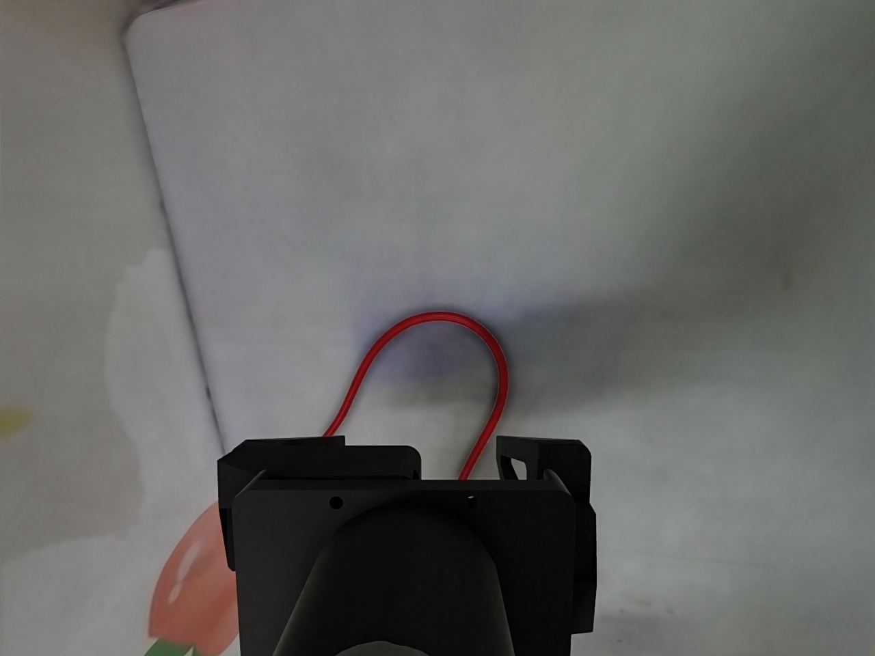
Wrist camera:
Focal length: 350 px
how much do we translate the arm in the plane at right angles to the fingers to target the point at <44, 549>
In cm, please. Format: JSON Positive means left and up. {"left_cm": 25.0, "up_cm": -7.8}
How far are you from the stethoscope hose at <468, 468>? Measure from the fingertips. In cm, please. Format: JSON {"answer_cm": 13.1}
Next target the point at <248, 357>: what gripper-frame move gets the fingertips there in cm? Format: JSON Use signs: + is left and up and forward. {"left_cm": 17.5, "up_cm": 2.8, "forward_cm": 13.9}
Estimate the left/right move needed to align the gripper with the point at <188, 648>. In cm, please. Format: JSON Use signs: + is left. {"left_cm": 22.4}
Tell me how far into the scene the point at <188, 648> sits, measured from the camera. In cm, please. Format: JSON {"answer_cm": 32.9}
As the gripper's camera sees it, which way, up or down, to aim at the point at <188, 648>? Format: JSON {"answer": "down"}
